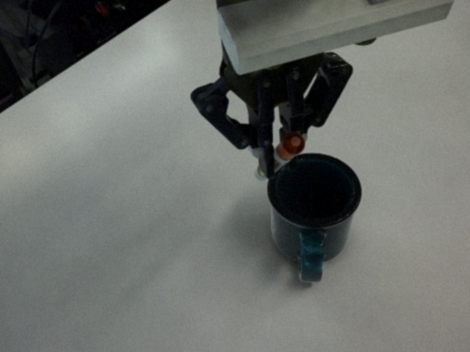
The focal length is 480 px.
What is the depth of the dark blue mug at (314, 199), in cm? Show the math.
Actual span ≈ 14.8 cm
Edge pixels: (314, 153), (314, 282)
Apparent span = 282 - 153 = 129 px
Depth = focal length · actual span / apparent span = 480 · 14.8 / 129 = 55.1 cm
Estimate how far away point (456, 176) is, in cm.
64.6
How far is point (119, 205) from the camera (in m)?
0.657
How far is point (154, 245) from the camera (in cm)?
61.1
